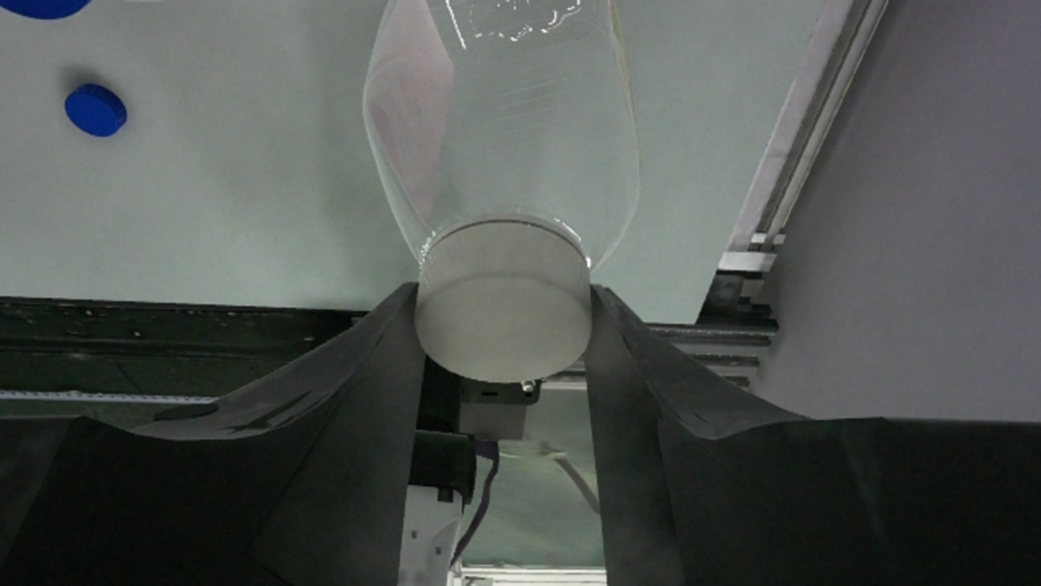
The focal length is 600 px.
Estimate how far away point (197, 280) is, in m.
0.482
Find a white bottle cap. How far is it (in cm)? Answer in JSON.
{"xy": [529, 295], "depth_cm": 13.1}
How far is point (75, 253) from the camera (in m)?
0.460
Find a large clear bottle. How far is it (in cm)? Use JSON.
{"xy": [529, 140], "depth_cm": 14.5}
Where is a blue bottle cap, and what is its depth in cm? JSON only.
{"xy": [108, 116], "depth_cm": 37.1}
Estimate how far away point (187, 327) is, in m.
0.517
